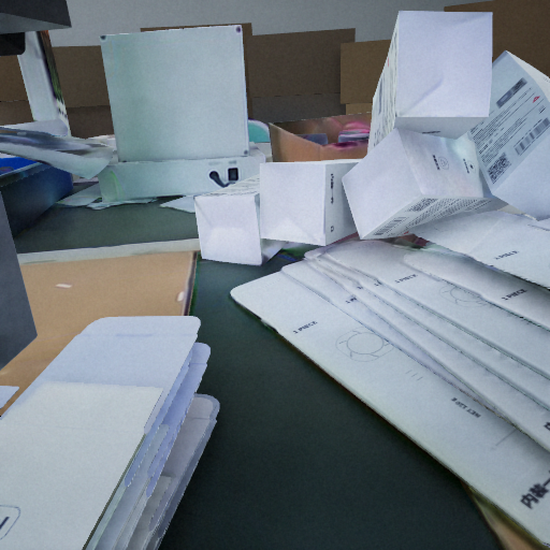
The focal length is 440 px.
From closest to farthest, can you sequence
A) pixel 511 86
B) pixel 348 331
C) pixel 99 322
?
1. pixel 99 322
2. pixel 348 331
3. pixel 511 86

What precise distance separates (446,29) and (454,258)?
146mm

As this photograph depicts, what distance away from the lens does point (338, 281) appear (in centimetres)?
31.1

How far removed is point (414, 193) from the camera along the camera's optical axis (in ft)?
0.934

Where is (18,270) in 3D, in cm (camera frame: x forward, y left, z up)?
(9.8, 5.7, 0.1)

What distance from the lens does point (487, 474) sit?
0.166 metres

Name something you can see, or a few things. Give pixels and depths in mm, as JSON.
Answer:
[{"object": "small folded white box", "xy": [237, 242], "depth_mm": 386}, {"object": "brown cardboard mat", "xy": [489, 514], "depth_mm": 152}, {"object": "large white box", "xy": [202, 102], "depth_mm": 644}]

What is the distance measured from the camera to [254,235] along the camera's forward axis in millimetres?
376

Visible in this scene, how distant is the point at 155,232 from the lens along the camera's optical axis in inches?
20.22

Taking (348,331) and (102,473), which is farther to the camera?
(348,331)

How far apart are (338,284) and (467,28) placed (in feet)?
0.594

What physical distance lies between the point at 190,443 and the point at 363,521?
0.241 ft

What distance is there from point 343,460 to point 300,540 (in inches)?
1.57

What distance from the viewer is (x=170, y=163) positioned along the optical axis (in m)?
0.656

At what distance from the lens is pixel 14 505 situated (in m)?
0.128

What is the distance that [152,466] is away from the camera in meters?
0.145

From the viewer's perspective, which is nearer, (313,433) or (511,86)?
(313,433)

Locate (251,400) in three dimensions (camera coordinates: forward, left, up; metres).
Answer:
(0.221, 0.012, -0.063)
